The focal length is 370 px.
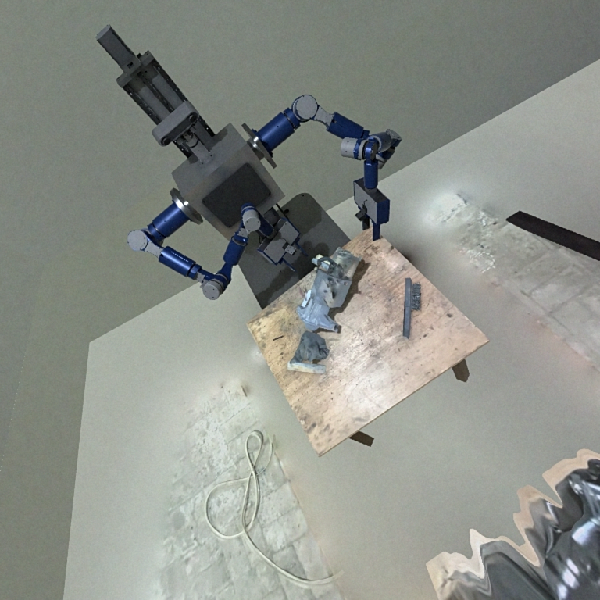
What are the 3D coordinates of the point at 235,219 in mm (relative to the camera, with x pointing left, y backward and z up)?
(241, -1380, 299)

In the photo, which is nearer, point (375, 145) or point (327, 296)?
point (375, 145)

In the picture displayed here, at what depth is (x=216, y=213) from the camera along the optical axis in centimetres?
132.6

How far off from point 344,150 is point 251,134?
0.349 m

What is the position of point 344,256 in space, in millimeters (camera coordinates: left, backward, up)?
(-160, -1315, 154)

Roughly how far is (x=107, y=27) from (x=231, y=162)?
491 millimetres

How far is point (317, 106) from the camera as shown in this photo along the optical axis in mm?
1226

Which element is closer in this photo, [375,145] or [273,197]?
[375,145]

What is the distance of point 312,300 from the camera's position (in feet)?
4.291

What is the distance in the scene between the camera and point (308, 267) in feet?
5.574

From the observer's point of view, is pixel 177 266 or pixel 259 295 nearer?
pixel 177 266

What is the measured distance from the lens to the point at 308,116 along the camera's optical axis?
122.9 centimetres

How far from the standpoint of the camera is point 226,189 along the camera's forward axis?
4.196 feet

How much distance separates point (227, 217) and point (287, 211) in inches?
24.47

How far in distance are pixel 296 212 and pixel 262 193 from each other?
1.835ft

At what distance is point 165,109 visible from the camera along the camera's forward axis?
1.294 metres

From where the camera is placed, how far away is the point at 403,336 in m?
1.219
